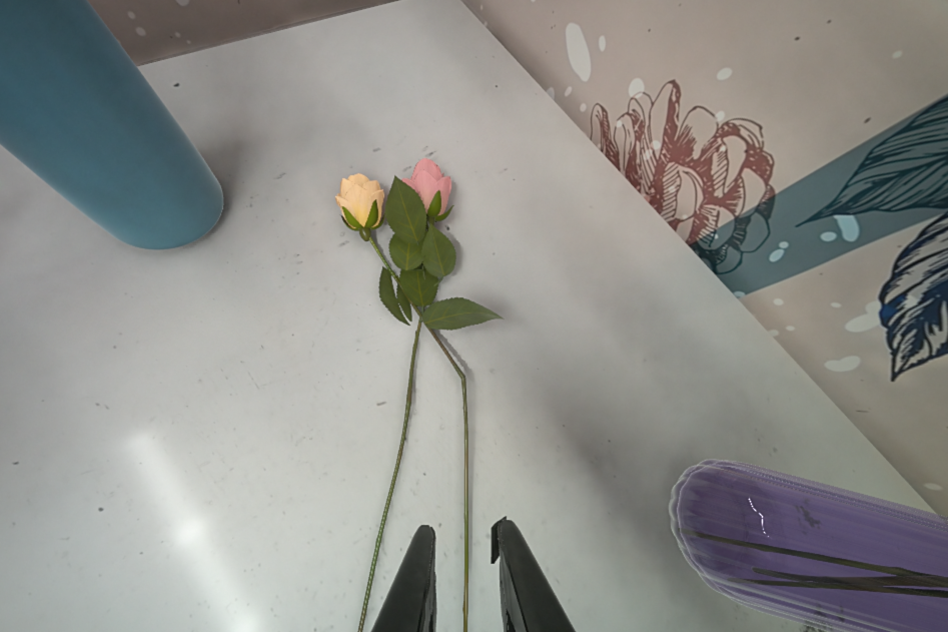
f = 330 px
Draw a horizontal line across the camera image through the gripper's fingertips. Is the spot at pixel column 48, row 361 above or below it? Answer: above
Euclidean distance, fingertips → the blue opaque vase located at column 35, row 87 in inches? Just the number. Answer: 10.9
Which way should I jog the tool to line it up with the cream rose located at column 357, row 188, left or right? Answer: left
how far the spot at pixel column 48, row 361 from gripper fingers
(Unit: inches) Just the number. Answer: 13.4
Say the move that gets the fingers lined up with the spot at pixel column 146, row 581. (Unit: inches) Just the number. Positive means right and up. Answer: [-8.1, -5.9]
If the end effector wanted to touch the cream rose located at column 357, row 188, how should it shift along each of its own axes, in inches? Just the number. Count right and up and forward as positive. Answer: [-3.6, 4.1, 10.0]
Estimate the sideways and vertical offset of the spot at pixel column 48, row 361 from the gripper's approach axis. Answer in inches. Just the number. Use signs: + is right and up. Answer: [-12.1, -0.9]
